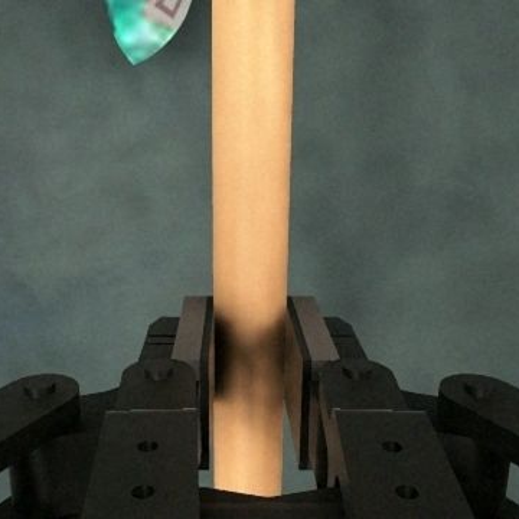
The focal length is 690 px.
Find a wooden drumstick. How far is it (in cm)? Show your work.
Position in the image: (257, 175)
Endpoints: (213, 248), (287, 248)
Span in pixels = 287 - 213 = 74 px
Actual span ≈ 1.5 cm
Depth = focal length * actual span / span in pixels = 690 * 1.5 / 74 = 14.0 cm
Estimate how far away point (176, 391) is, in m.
0.107
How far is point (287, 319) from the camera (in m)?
0.145
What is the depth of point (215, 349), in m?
0.148
